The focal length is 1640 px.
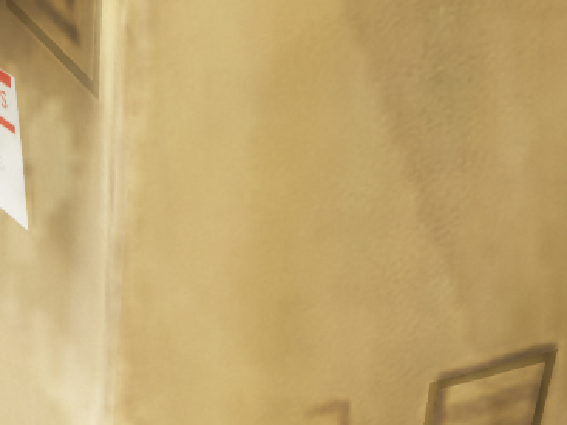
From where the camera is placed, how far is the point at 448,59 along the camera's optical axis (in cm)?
35.9

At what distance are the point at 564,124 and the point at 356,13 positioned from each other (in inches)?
2.95

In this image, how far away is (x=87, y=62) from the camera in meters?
0.339

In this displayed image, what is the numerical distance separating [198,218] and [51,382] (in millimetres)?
75

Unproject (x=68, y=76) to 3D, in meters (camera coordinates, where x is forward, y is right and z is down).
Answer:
(0.350, -0.045, -0.029)

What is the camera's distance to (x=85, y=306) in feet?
1.208

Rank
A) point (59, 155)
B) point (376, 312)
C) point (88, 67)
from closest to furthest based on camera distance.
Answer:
point (88, 67), point (59, 155), point (376, 312)

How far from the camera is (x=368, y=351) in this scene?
39.8cm

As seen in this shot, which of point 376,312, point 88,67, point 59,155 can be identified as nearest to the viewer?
point 88,67

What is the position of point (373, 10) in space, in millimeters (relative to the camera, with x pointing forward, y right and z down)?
(341, 19, -42)

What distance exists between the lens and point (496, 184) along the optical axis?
38.9cm

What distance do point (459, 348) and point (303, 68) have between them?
10.6 cm

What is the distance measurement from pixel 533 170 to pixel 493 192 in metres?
0.012

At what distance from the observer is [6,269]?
41.4 cm

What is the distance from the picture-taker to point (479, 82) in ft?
1.206

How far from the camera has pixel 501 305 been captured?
41.4 centimetres

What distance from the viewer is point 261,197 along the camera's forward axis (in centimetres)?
35.4

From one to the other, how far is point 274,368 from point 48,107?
3.15 inches

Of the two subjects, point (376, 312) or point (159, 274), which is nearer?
point (159, 274)

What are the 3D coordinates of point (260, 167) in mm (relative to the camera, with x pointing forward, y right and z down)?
(349, -5, -10)

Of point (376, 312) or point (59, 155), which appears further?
point (376, 312)

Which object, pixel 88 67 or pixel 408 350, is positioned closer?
pixel 88 67
